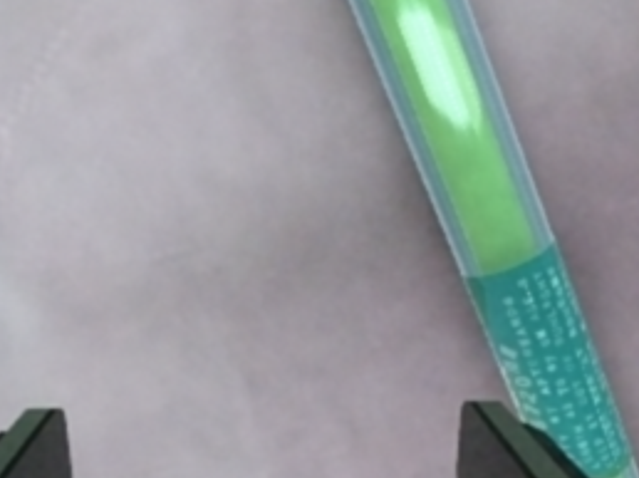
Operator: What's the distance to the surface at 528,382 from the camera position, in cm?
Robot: About 21.2 centimetres.
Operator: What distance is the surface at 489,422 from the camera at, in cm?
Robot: About 12.7 centimetres.
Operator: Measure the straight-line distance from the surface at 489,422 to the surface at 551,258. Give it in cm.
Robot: About 9.0 centimetres.
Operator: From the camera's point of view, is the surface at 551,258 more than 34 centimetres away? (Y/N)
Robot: N.
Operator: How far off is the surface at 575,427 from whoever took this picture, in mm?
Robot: About 212 millimetres.
